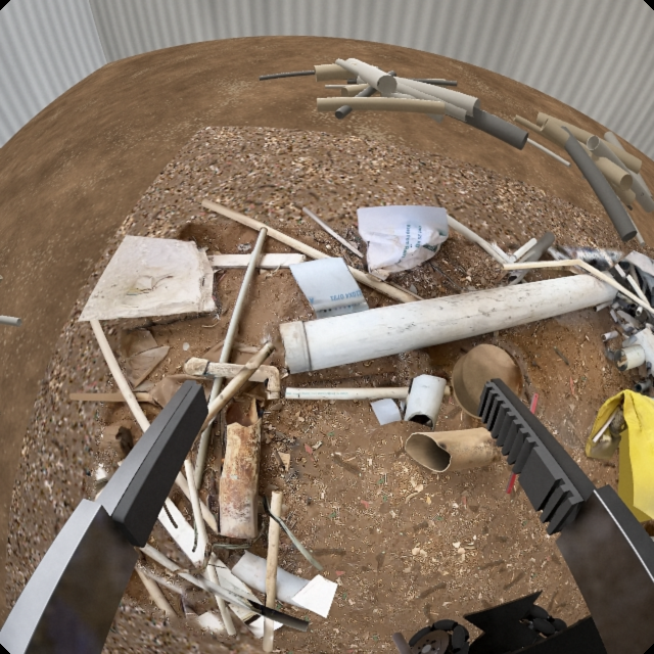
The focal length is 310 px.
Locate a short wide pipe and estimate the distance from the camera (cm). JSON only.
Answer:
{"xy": [427, 407], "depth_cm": 62.6}

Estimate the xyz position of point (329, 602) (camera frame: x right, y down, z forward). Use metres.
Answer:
(0.006, 0.607, 0.504)

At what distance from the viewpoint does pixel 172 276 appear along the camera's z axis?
31.69 inches

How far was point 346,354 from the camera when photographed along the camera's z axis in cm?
67.5

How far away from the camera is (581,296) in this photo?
0.77 metres

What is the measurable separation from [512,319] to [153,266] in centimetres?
102.5

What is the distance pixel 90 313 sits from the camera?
727 mm

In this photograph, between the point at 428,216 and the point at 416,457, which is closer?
the point at 416,457

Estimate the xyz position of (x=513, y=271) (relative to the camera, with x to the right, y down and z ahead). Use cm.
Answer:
(59.0, -17.6, 86.1)

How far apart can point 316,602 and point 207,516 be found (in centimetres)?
30.7

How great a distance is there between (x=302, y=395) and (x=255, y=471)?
0.660ft

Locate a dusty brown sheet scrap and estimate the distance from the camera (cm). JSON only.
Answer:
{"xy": [148, 361], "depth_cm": 73.3}

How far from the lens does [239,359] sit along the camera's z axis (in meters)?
0.74

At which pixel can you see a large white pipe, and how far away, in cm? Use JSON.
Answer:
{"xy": [506, 301], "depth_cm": 72.3}

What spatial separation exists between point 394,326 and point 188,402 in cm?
62.7

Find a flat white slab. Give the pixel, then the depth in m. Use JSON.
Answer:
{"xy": [178, 268], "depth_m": 0.818}

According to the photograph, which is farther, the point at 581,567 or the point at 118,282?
the point at 118,282

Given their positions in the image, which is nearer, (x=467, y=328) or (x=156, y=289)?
(x=467, y=328)

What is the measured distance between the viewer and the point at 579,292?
0.76 m

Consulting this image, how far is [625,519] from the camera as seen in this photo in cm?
3.2

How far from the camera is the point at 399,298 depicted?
0.83m

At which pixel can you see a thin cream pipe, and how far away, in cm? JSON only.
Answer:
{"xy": [367, 391], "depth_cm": 70.5}

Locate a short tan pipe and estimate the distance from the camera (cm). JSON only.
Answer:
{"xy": [438, 456], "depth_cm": 66.2}
